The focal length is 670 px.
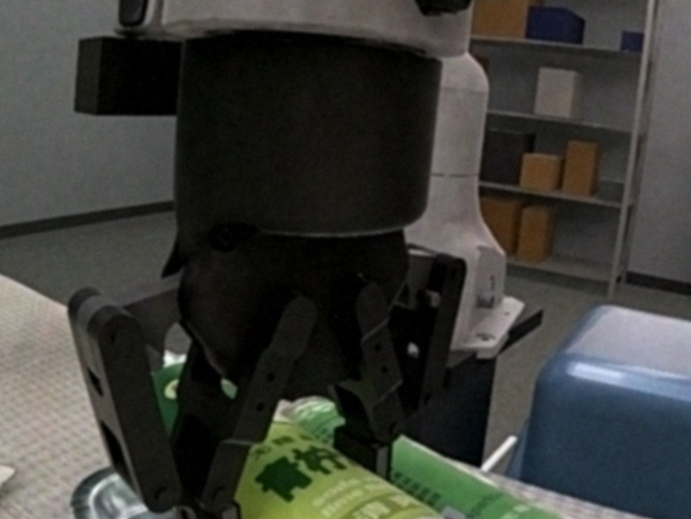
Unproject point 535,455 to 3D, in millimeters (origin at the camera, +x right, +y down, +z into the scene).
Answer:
(144, 154, 490)

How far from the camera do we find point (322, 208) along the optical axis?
0.160 metres

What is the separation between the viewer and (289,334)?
0.590ft

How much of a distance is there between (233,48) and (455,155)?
35.8 cm

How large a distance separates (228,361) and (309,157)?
0.062 m

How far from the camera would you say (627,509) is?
45.1cm

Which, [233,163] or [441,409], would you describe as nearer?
[233,163]

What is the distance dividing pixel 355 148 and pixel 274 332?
53 mm

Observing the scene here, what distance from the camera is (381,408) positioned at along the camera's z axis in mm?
224

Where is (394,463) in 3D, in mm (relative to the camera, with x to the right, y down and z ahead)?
(19, 85, 270)

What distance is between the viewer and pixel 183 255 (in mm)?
177

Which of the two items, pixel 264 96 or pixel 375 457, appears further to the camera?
pixel 375 457

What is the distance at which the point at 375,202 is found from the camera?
165mm

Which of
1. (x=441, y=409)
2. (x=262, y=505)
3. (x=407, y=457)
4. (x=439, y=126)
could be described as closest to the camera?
(x=262, y=505)

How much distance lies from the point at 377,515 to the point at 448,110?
1.168ft

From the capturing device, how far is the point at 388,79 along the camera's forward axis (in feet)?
0.517

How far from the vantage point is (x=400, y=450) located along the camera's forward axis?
0.915 feet

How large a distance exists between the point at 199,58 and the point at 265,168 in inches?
1.36

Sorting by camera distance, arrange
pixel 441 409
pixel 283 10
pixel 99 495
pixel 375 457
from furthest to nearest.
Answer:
pixel 441 409 > pixel 99 495 > pixel 375 457 > pixel 283 10

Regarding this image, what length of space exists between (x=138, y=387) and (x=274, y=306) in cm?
4.3

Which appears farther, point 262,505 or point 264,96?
point 262,505

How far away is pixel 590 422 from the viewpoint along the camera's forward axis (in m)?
0.457

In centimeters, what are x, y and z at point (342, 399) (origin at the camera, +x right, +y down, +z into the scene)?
(-0.2, 5.0, 23.9)
